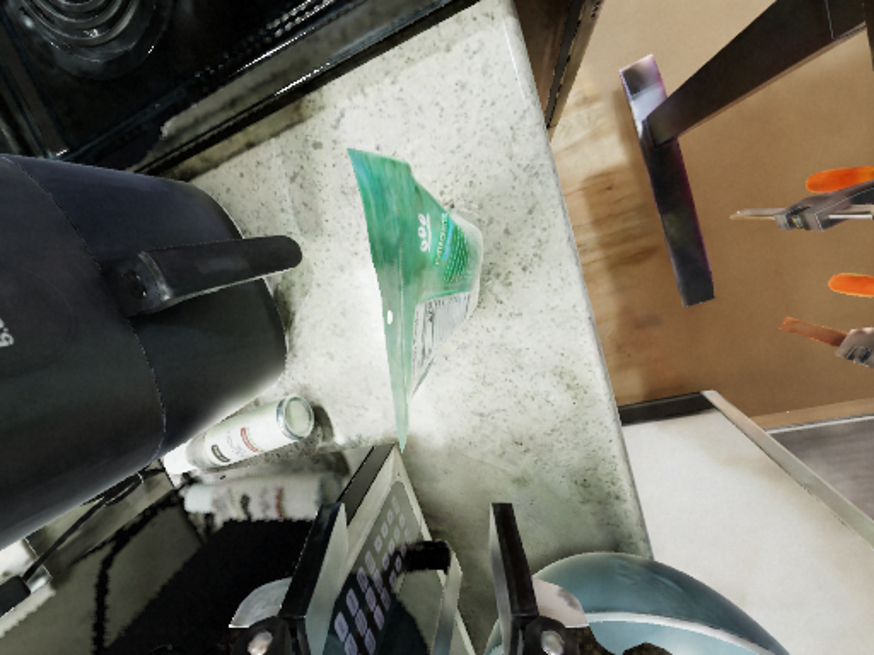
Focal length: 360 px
Operator: tcp to the bottle @ (x=284, y=423) along the approach axis, how far
(A) 135 millimeters (B) 78 millimeters (C) 232 millimeters (D) 45 millimeters
Robot: C
Operator: whats the distance to the green bag @ (x=422, y=239) from the gripper fingers
(A) 141 millimeters (B) 76 millimeters (C) 41 millimeters (D) 261 millimeters
Robot: A
Operator: Need to align with the point at (x=137, y=57): what's my horizontal and vertical correction?
(A) left by 249 millimeters, then down by 232 millimeters (B) right by 249 millimeters, then down by 232 millimeters (C) left by 249 millimeters, then up by 232 millimeters (D) right by 249 millimeters, then up by 232 millimeters
Robot: C
Operator: In the direction the gripper is pointing, how far off is the point at (x=137, y=57)?
(A) 71 millimeters (B) 109 millimeters (C) 257 millimeters (D) 167 millimeters
Robot: C
Operator: Should the jaws be shifted right to match up with the bottle @ (x=284, y=423)?
(A) No (B) Yes
Robot: A
Operator: So how far away from us is the point at (x=577, y=331) in this picture?
(A) 1075 millimeters (B) 190 millimeters (C) 604 millimeters (D) 339 millimeters
Robot: D
Operator: Does the point at (x=28, y=425) lie closer than 500 millimeters to the tips of the claw?
(A) No (B) Yes
Robot: B
